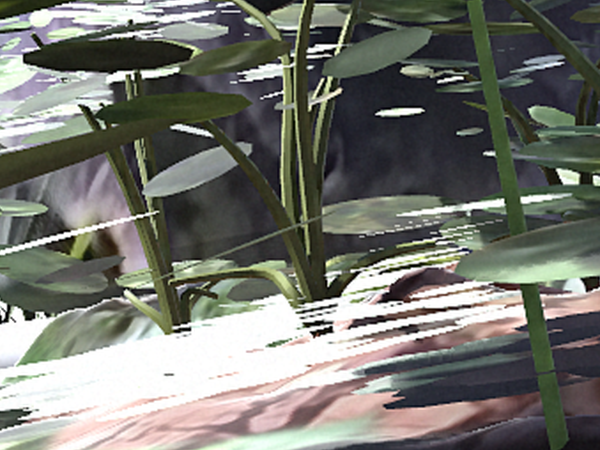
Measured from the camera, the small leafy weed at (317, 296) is 232 mm away.
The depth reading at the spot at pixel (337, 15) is 252 mm.
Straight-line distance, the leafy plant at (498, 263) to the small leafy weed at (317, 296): 127 mm.
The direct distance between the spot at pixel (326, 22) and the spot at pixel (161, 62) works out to 111 mm.
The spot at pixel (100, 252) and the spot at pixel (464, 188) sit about 113 mm from each other.
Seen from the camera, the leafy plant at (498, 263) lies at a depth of 106 mm.
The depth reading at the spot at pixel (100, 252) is 430 mm.
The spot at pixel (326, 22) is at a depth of 246 mm.
